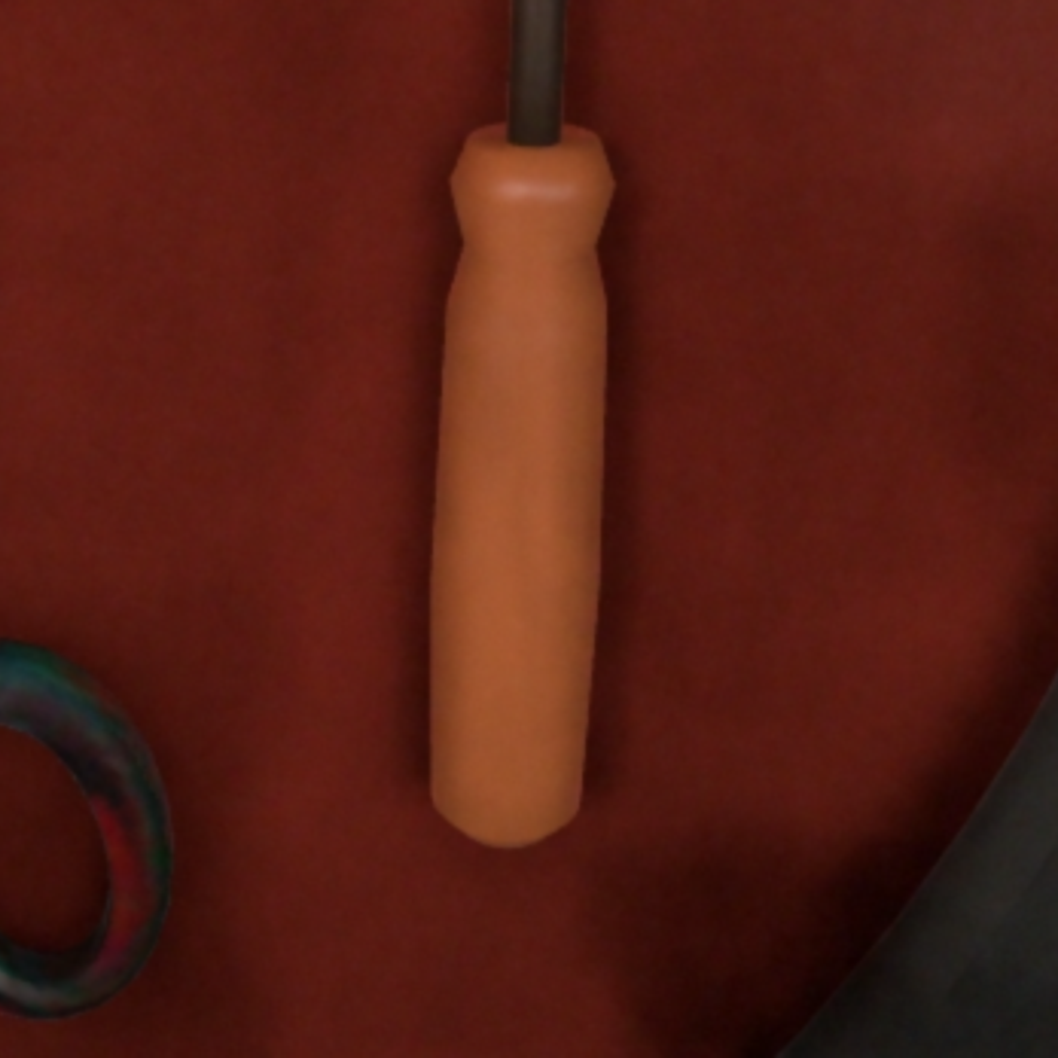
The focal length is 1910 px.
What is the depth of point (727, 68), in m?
0.179
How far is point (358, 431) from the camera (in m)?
0.196
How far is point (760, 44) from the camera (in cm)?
17.8
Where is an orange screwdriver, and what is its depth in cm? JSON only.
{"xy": [504, 657], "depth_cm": 18.9}
